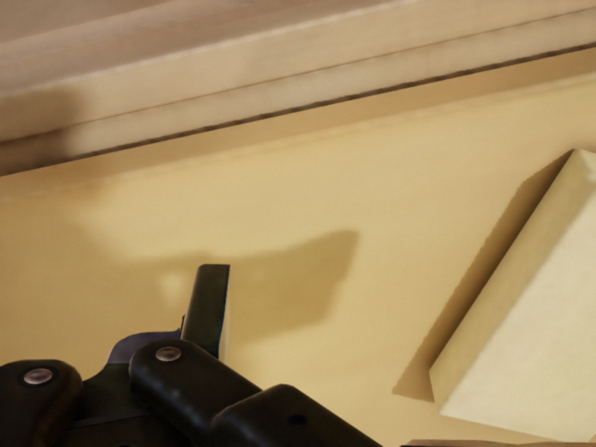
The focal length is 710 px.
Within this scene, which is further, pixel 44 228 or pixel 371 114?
pixel 44 228

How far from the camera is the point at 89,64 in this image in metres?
0.266

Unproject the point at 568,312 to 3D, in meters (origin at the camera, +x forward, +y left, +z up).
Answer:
(0.245, -0.093, -0.031)

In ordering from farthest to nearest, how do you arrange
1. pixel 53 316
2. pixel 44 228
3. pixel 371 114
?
pixel 53 316 > pixel 44 228 > pixel 371 114

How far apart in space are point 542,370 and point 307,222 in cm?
10.4

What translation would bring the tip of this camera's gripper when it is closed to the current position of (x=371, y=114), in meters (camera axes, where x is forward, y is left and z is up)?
(0.060, 0.005, 0.049)

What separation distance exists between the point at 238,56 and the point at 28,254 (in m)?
0.105

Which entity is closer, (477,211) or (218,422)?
(218,422)

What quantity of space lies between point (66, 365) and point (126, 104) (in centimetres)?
17.3

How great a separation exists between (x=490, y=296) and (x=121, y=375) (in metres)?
0.176

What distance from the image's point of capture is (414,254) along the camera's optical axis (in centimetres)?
26.0

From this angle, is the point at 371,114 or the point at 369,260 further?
the point at 369,260

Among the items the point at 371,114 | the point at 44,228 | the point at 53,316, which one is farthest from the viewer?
the point at 53,316

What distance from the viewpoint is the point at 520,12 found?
0.803 feet

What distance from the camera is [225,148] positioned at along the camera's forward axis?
236 millimetres

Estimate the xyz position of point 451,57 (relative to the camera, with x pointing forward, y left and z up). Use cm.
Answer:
(25.8, -5.6, 6.0)

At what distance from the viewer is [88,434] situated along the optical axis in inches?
4.07

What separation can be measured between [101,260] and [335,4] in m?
0.126

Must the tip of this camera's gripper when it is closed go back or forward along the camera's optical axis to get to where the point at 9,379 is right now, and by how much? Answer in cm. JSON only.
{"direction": "back", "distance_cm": 6.7}

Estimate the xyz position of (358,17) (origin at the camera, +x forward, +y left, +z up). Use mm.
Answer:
(245, -21, 71)

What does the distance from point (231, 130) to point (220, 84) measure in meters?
0.025

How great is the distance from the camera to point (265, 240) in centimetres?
25.6

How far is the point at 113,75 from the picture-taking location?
258mm

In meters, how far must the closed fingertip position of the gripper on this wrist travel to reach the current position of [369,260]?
0.091

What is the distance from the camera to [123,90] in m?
0.262

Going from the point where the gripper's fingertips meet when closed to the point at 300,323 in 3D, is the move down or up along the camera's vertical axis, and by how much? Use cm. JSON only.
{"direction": "down", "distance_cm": 2.5}

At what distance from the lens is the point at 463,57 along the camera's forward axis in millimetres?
258
